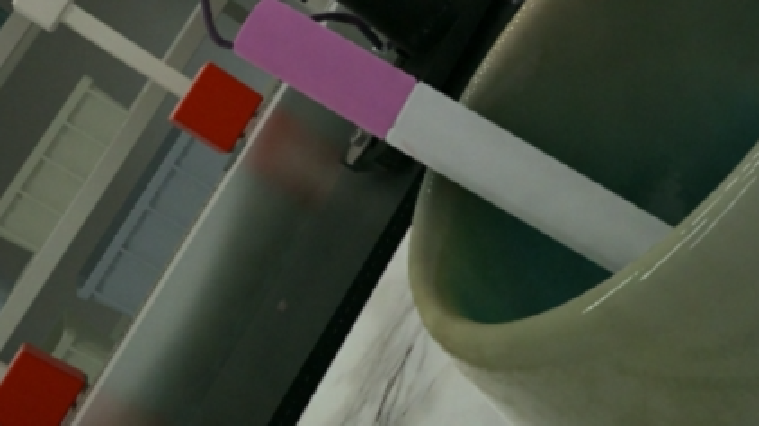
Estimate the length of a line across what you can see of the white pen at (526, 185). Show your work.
Actual span ≈ 1.2 cm
Endpoints: (511, 213), (545, 154)
Span in pixels = √((545 − 511)² + (213 − 154)²) = 68 px
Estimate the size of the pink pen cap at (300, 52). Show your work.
Actual span ≈ 3.0 cm
Endpoints: (245, 21), (401, 110)
Span in pixels = √((401 − 245)² + (110 − 21)²) = 180 px
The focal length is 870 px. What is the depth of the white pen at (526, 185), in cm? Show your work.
Distance = focal length × actual span / span in pixels = 870 × 1.2 / 68 = 15.4 cm
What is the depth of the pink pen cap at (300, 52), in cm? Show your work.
Distance = focal length × actual span / span in pixels = 870 × 3.0 / 180 = 14.5 cm
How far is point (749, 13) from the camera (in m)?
0.17
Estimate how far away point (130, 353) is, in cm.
82.6
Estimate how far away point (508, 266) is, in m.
0.17
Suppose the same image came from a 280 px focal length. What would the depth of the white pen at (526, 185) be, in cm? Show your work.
Distance = focal length × actual span / span in pixels = 280 × 1.2 / 68 = 4.9 cm
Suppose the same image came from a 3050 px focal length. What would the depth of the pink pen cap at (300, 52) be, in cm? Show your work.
Distance = focal length × actual span / span in pixels = 3050 × 3.0 / 180 = 50.8 cm
